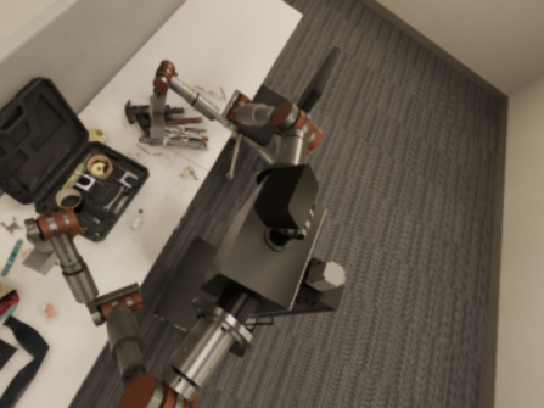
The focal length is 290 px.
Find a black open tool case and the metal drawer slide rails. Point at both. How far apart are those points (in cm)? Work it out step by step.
Black open tool case: pixel (99, 191), depth ≈ 114.3 cm
Metal drawer slide rails: pixel (195, 144), depth ≈ 133.7 cm
Offset in the image plane ≈ 43.1 cm
Depth offset = 133.7 - 114.3 = 19.4 cm
Total distance = √(offset in the image plane² + depth offset²) = √(43.1² + 19.4²) = 47.3 cm
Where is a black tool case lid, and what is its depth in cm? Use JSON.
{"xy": [46, 139], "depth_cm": 102.9}
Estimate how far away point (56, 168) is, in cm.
107.8
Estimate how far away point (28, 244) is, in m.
1.03
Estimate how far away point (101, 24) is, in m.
1.10
